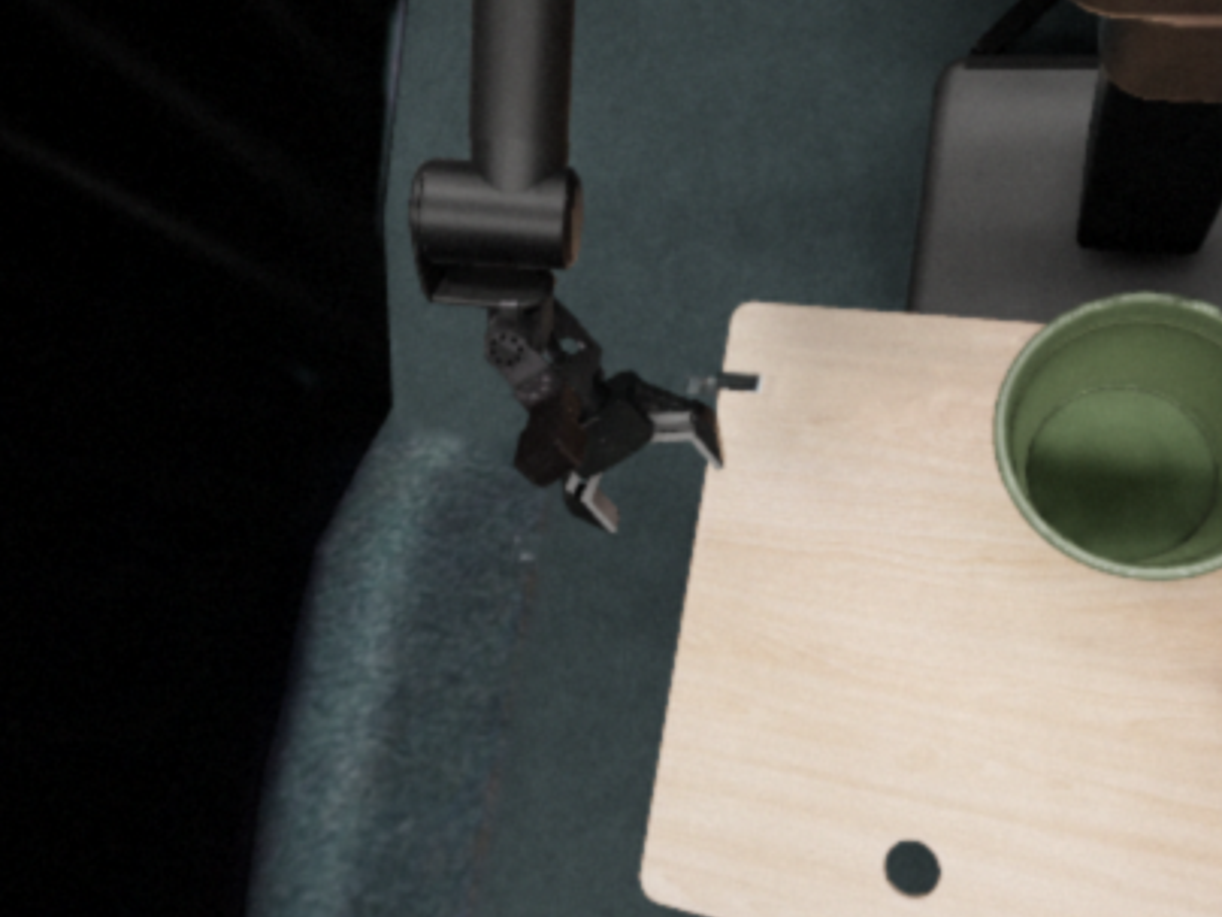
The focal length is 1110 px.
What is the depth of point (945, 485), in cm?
105.8
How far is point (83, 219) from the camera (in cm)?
129.0
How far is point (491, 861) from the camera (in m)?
1.762
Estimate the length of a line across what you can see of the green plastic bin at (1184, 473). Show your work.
Actual size ≈ 21.6 cm
Edge pixels: (1087, 565), (1217, 306)
Apparent size = √((1217 − 1087)² + (565 − 306)²) = 290 px
